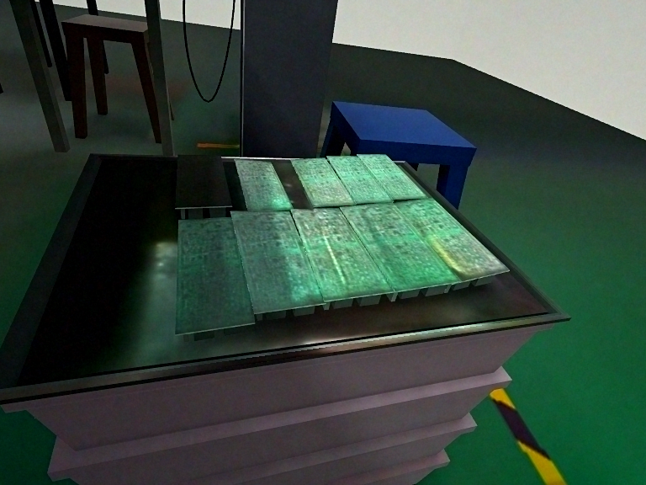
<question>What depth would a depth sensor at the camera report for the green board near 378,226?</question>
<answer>416 mm or so.</answer>
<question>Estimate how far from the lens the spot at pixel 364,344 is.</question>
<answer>That's 303 mm.</answer>
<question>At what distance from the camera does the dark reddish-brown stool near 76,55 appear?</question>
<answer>Estimated at 1399 mm.</answer>
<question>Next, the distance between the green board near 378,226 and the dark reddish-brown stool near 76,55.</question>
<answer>Around 1587 mm.</answer>
